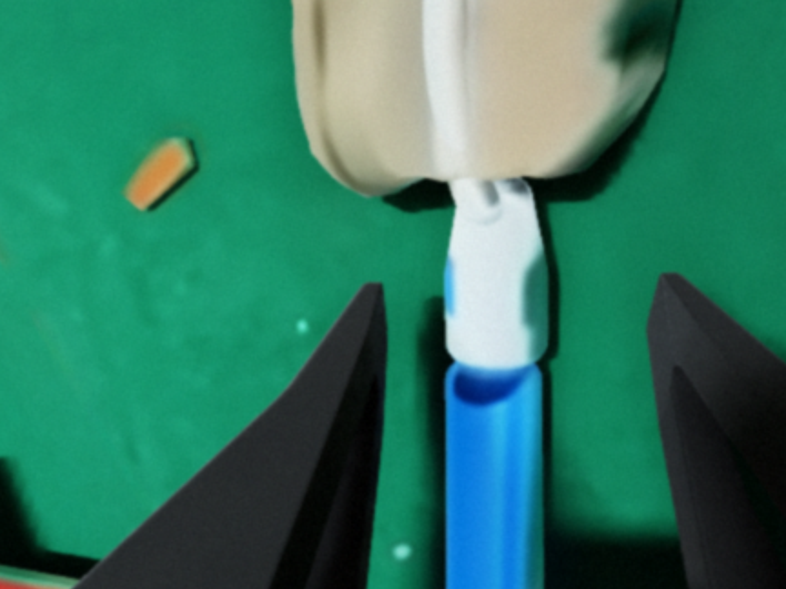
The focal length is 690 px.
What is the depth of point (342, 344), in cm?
9.4
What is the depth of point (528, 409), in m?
0.135
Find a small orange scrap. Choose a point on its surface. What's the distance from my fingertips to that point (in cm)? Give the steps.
Where the fingertips would meet: pixel (517, 304), depth ≈ 11.8 cm
Small orange scrap: pixel (159, 169), depth ≈ 13.5 cm
Forward = object depth - fingertip depth = 13.5 - 11.8 = 1.7 cm
Right of the fingertips ≈ -6.9 cm
Down from the fingertips ≈ -2.4 cm
Straight-line distance = √(forward² + right² + down²) = √(1.7² + (-6.9)² + (-2.4)²) = 7.5 cm
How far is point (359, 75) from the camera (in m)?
0.110
